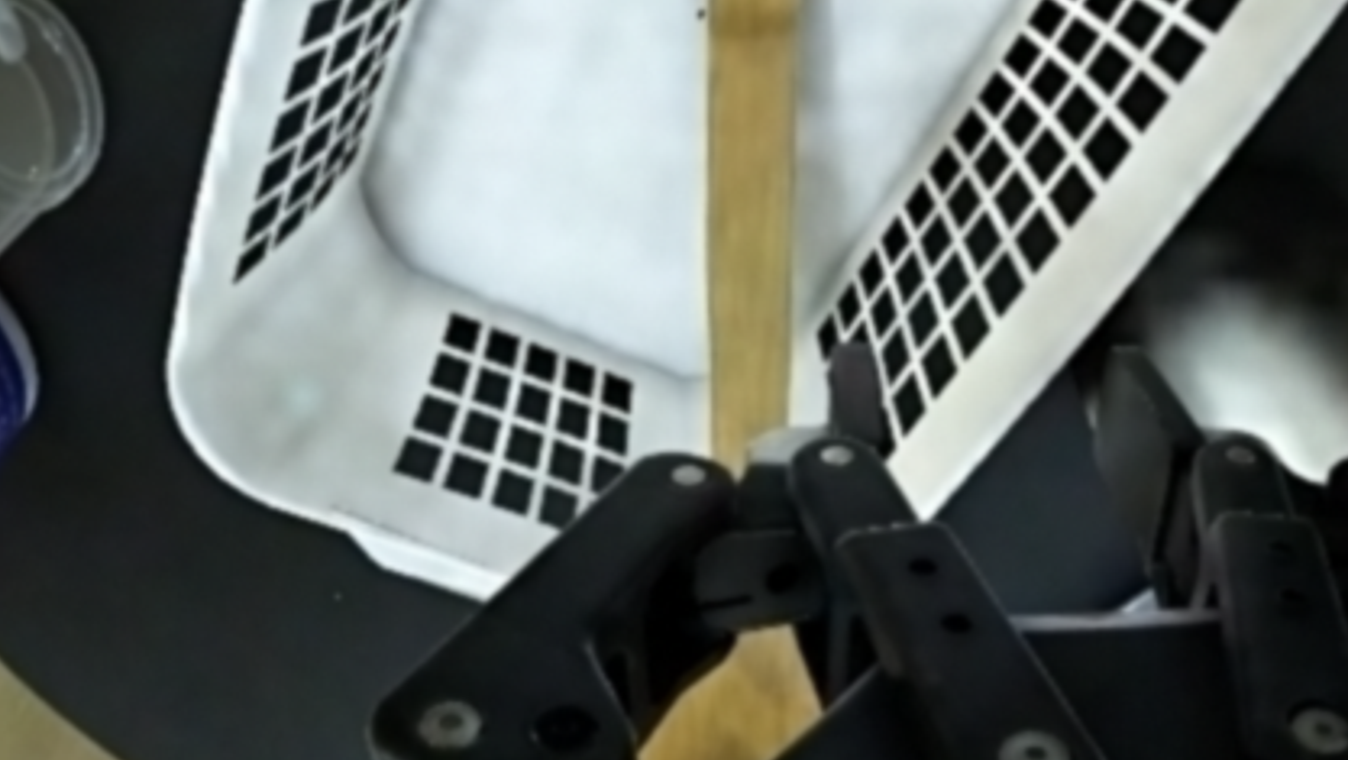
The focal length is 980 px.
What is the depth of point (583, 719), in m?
0.073
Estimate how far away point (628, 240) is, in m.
0.326
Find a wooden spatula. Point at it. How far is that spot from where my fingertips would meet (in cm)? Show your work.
Where the fingertips would meet: pixel (983, 397), depth ≈ 16.9 cm
Wooden spatula: pixel (754, 266), depth ≈ 25.8 cm
Forward = object depth − fingertip depth = 25.8 − 16.9 = 8.9 cm
Right of the fingertips ≈ -4.4 cm
Down from the fingertips ≈ -2.0 cm
Total distance = √(forward² + right² + down²) = √(8.9² + (-4.4)² + (-2.0)²) = 10.1 cm
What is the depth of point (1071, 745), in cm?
6.8
